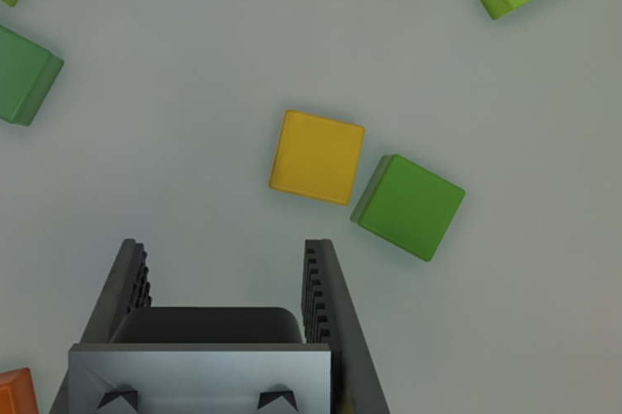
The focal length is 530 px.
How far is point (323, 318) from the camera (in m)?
0.120
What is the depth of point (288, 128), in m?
0.185
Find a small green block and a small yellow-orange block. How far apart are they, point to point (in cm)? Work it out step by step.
Small green block: pixel (23, 76), depth ≈ 18.4 cm
Small yellow-orange block: pixel (318, 162), depth ≈ 18.5 cm
Offset across the image ≈ 10.7 cm
Depth offset = 18.5 − 18.4 = 0.1 cm
Total distance = √(offset across the image² + depth offset²) = √(10.7² + 0.1²) = 10.7 cm
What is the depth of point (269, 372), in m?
0.055
